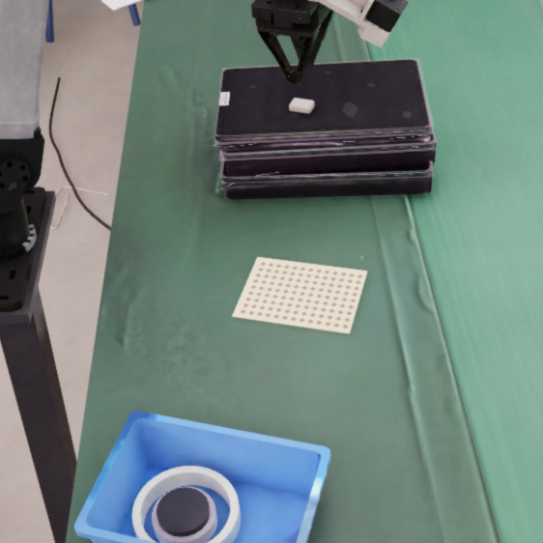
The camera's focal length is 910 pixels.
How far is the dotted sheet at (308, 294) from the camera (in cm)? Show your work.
True size ~ 11.9 cm
Edges: (245, 285), (358, 302)
Size in pixels = sqrt((358 - 245)**2 + (302 - 285)**2) = 114 px
Distance = focal length * true size / size in pixels = 910 * 11.9 / 114 = 95.0 cm
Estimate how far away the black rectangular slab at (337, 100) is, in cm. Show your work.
True size ~ 24.1 cm
Edges: (218, 106), (427, 96)
Size in pixels = sqrt((427 - 218)**2 + (106 - 96)**2) = 209 px
Distance = focal length * true size / size in pixels = 910 * 24.1 / 209 = 104.9 cm
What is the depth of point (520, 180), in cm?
107.9
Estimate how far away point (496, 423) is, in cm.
80.2
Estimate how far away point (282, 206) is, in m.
1.057
